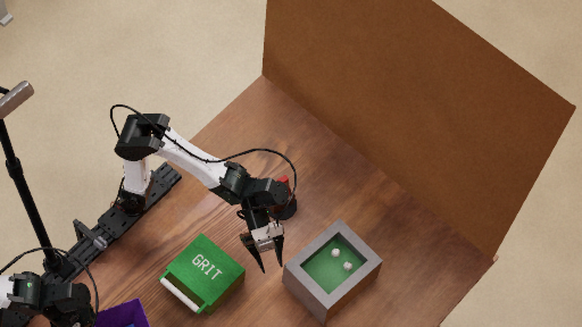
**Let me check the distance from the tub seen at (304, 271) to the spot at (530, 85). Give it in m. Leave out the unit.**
0.79

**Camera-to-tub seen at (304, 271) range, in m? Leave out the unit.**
2.89

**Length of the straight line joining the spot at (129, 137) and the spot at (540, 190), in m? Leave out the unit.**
1.80

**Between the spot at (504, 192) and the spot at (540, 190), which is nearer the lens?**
spot at (504, 192)

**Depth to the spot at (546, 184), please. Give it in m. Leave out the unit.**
4.01

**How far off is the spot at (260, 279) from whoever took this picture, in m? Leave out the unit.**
3.00

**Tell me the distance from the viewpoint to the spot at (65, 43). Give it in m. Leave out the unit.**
4.15

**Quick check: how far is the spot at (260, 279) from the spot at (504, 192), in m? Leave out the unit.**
0.66

